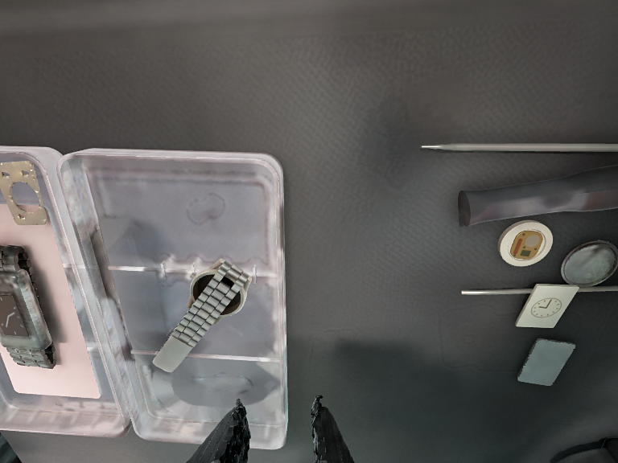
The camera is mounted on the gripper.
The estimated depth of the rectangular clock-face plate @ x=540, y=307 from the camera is 160mm.
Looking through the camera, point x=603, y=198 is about 125mm away.
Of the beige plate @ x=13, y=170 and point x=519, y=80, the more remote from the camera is the beige plate @ x=13, y=170.
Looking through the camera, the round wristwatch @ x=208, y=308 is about 164mm away.
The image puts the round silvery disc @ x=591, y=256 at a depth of 152mm.
